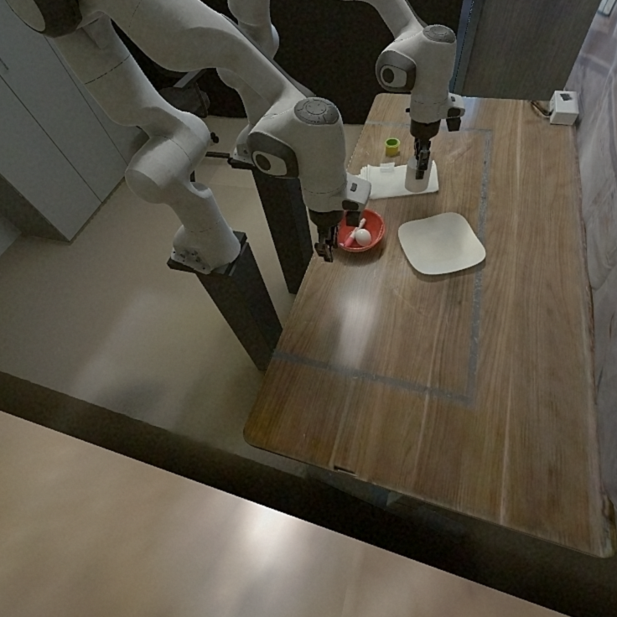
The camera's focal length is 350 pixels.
camera distance: the white dish at <432, 250> less than the white power strip box at <561, 105>? -> yes
camera distance: pixel <437, 292> less than pixel <531, 63>? -> yes
camera distance: pixel <91, 46> less than the white paper roll at <411, 184>? -> yes
